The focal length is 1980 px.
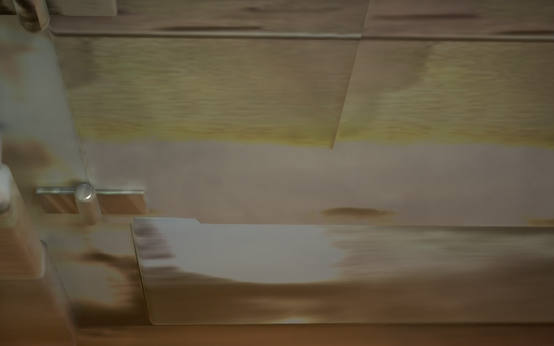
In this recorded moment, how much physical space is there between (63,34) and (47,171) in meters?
0.192

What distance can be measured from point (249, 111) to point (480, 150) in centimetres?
10.1

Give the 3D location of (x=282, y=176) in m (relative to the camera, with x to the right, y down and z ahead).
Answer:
(0.002, 0.001, 0.775)

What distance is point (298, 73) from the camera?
0.634m

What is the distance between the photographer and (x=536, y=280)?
3.325 feet

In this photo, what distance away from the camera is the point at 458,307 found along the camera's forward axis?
1092mm

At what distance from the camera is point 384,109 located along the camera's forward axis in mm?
676

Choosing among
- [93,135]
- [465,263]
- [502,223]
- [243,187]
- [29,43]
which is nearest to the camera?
[29,43]

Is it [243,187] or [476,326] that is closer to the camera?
[243,187]

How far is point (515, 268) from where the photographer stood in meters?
0.981

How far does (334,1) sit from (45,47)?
102 mm

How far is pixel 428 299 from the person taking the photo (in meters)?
1.066

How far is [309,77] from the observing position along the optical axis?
0.638 metres

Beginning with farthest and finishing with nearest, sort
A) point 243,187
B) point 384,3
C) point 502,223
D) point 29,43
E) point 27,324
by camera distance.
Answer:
point 27,324 > point 502,223 > point 243,187 > point 29,43 > point 384,3

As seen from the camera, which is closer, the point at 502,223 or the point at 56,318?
the point at 502,223

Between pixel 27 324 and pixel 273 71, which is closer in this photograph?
pixel 273 71

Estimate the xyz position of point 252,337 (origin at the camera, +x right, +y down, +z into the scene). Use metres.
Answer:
(-0.016, 0.104, 1.248)

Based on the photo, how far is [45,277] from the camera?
2.993 feet

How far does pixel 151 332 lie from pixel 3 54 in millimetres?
641

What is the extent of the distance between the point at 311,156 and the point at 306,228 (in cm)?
14.0

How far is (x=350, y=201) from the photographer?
820mm

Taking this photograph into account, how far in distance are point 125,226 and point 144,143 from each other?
166mm

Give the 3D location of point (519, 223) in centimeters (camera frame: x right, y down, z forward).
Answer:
(10.6, 2.2, 86.2)
